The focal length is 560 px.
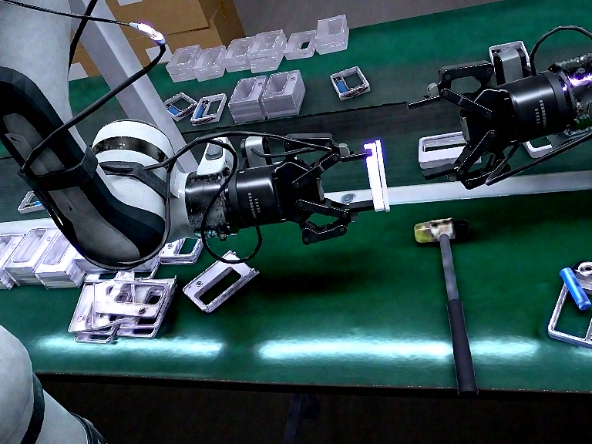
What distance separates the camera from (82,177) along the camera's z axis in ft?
1.73

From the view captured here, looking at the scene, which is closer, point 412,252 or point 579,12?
point 412,252

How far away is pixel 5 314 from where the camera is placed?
96.3 centimetres

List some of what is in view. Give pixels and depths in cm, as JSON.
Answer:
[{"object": "mallet", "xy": [455, 228], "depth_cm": 78.6}, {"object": "white housing", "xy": [573, 278], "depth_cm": 67.4}]

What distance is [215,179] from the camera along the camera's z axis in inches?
27.25

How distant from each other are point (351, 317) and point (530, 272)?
0.24 meters

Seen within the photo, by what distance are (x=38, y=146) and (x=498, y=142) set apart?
0.51 meters

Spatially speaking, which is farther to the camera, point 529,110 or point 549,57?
point 549,57

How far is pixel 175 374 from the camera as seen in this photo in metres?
0.77

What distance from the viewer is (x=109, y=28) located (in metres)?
0.76

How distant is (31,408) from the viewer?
459 millimetres

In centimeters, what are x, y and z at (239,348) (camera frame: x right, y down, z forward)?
(-7.7, 17.3, 77.2)

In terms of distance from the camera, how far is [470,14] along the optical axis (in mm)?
1257

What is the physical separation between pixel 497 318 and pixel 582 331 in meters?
0.09

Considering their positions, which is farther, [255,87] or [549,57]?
[255,87]

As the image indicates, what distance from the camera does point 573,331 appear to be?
2.150 ft

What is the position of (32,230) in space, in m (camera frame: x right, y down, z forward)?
(-0.483, 0.016, 1.036)

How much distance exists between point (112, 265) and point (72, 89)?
1.16 metres
